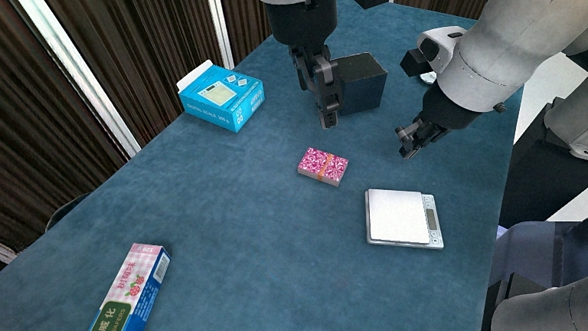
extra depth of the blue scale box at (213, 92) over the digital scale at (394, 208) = 16.3 cm
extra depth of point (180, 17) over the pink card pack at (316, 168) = 38.8 cm
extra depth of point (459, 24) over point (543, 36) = 68.6 cm
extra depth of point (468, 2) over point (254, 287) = 102.6 cm
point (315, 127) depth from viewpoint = 70.6 cm
